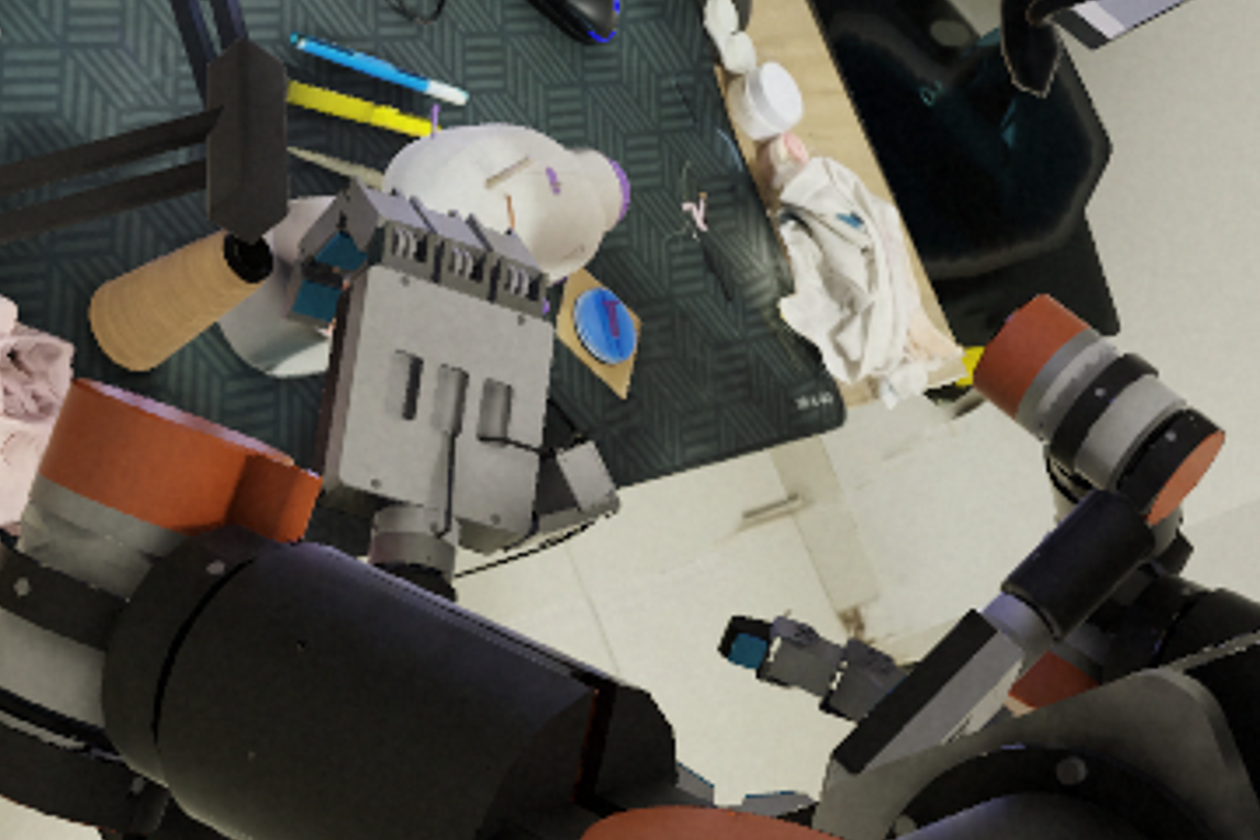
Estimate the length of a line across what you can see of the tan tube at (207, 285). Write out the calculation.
Actual size ≈ 11.1 cm
Edge pixels: (98, 341), (272, 253)
Size in pixels = √((272 - 98)² + (341 - 253)²) = 195 px
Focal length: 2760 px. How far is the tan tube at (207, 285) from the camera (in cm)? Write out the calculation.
Depth = focal length · actual size / size in pixels = 2760 · 11.1 / 195 = 157.1 cm
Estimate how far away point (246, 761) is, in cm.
91.4
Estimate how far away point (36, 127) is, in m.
1.53
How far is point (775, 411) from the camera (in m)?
2.01
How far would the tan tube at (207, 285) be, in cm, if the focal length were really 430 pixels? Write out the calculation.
Depth = focal length · actual size / size in pixels = 430 · 11.1 / 195 = 24.5 cm
